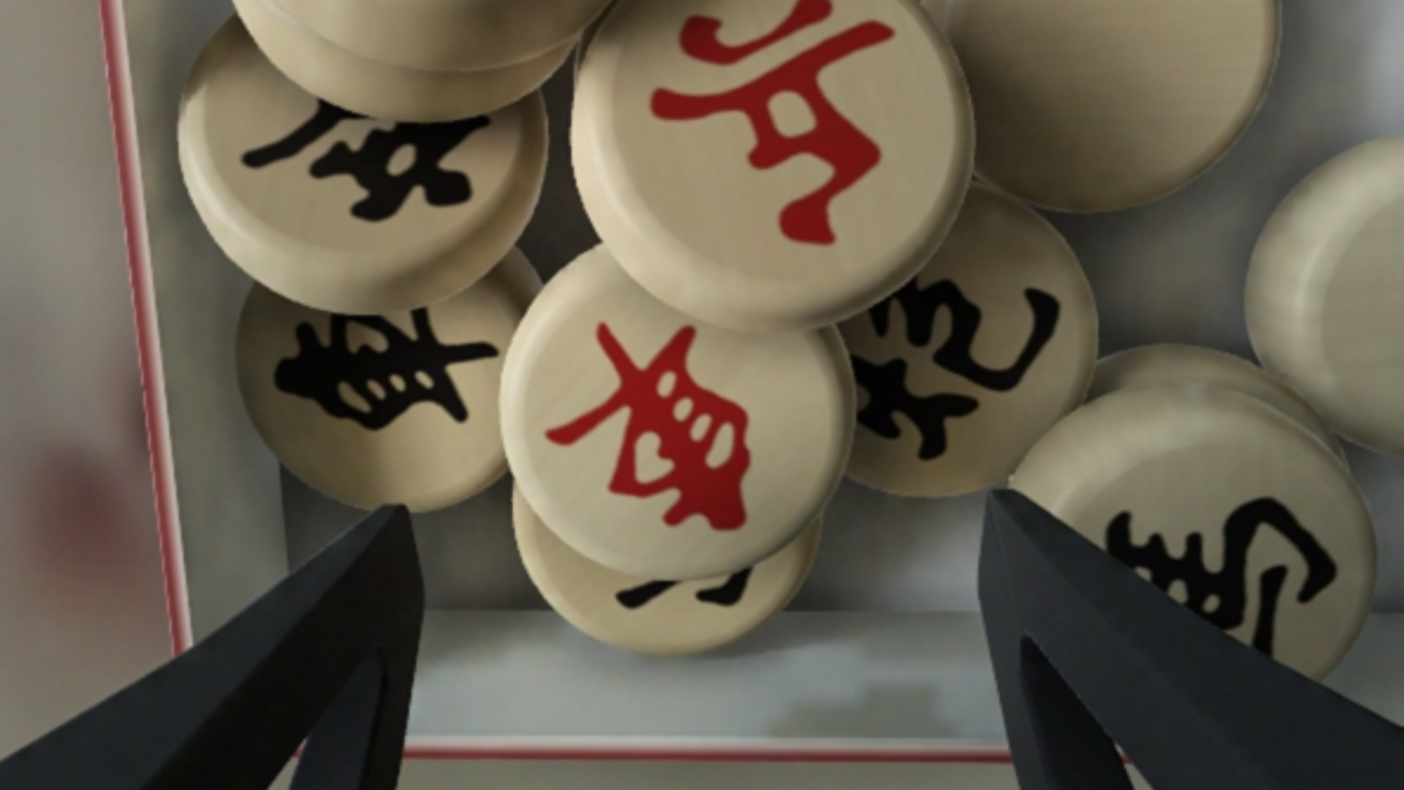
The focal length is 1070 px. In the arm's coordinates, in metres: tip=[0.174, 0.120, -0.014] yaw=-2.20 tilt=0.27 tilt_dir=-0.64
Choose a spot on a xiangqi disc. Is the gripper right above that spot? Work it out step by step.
Xiangqi disc: pixel (1125, 17)
Where the gripper would land: (694, 469)
Error right in the image ≈ 0.057 m
Error up in the image ≈ 0.054 m
Image right, in the arm's axes = (cos(yaw), sin(yaw)) = (cos(-2.20), sin(-2.20)) = (-0.589, -0.808)
Image up, in the arm's axes = (-sin(yaw), cos(yaw)) = (0.808, -0.589)
Move = error right × image right + error up × image up = 0.057 × (-0.589, -0.808) + 0.054 × (0.808, -0.589) = (0.010, -0.078) m
New position = tip + move = (0.174, 0.120) + (0.010, -0.078) = (0.184, 0.042) m
Distance to move = √(0.010² + (-0.078)²) = 0.079 m
Lined up (within 0.02 m)? 0.079 ≥ 0.02, so no
